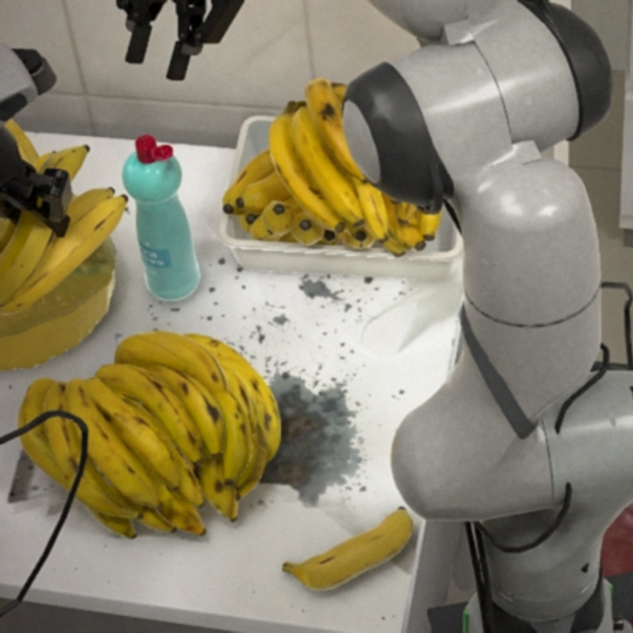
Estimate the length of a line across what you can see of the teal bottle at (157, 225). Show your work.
True size ≈ 5.8 cm
Endpoints: (136, 229), (187, 220)
Size in the image = √((187 − 136)² + (229 − 220)²) = 52 px
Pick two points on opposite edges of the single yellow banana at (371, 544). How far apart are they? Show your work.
True size ≈ 13.1 cm
Endpoints: (299, 580), (412, 525)
Size in the image = √((412 − 299)² + (580 − 525)²) = 126 px
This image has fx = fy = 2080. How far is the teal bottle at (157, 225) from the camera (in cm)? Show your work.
Depth = focal length × true size / size in the image = 2080 × 5.8 / 52 = 232.0 cm
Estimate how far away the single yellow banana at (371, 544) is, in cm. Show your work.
Depth = focal length × true size / size in the image = 2080 × 13.1 / 126 = 216.3 cm
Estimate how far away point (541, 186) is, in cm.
158.0
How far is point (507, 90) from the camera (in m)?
1.588
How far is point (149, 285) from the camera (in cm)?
240.0
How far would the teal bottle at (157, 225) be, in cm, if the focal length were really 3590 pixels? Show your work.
Depth = focal length × true size / size in the image = 3590 × 5.8 / 52 = 400.4 cm
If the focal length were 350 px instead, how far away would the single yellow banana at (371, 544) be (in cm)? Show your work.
Depth = focal length × true size / size in the image = 350 × 13.1 / 126 = 36.4 cm
